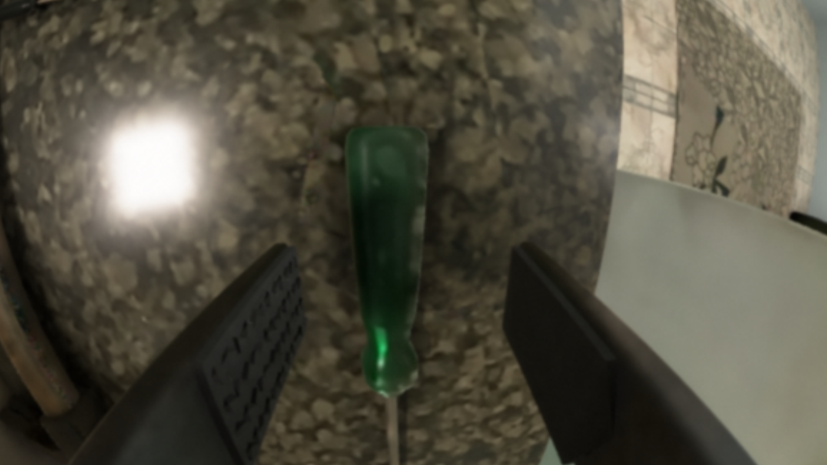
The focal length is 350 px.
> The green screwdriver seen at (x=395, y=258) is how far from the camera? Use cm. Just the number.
11.7
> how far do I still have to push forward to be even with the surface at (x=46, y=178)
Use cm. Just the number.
2.1
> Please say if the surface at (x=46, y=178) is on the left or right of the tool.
left
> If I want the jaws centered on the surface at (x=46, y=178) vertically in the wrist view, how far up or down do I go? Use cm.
4.6 up
